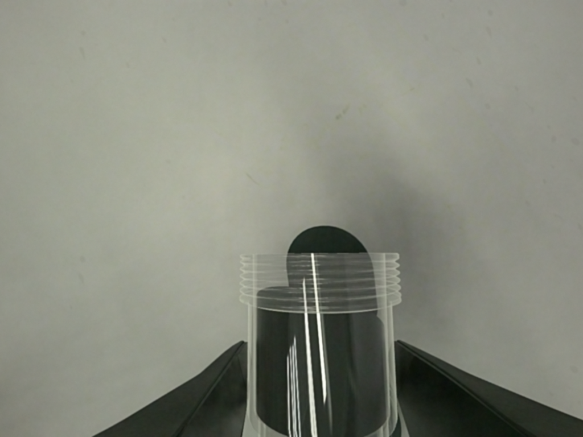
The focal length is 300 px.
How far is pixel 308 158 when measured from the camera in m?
0.187

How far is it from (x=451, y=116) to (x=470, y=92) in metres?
0.020

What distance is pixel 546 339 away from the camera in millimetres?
186

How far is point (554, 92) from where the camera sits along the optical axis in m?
0.186

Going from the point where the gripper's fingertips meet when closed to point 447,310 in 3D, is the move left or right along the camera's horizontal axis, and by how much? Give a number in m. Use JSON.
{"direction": "right", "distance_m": 0.088}

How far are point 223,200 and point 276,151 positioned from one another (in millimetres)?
46

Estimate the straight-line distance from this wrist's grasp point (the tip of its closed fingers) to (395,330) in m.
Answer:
0.100

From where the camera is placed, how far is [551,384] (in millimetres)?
186

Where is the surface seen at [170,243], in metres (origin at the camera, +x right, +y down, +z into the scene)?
(-0.077, 0.016, 0.187)

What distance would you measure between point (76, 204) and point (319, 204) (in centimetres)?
15.4

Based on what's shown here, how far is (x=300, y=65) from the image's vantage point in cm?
18.7

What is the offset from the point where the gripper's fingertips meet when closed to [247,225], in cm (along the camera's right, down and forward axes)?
(-3.8, -4.0, 7.9)

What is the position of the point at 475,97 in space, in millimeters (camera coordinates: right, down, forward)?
(116, -76, 186)

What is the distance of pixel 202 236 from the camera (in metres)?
0.187

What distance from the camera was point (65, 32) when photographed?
0.614 ft

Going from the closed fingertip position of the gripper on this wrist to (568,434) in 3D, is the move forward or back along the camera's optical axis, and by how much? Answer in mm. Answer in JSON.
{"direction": "back", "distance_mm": 61}

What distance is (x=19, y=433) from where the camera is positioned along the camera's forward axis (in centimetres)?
18.8

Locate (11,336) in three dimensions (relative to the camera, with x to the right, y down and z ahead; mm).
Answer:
(-178, 75, 188)

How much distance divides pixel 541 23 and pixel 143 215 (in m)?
0.279

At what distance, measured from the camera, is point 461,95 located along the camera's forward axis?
0.186 m

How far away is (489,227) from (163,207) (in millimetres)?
207

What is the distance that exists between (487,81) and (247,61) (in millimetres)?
152
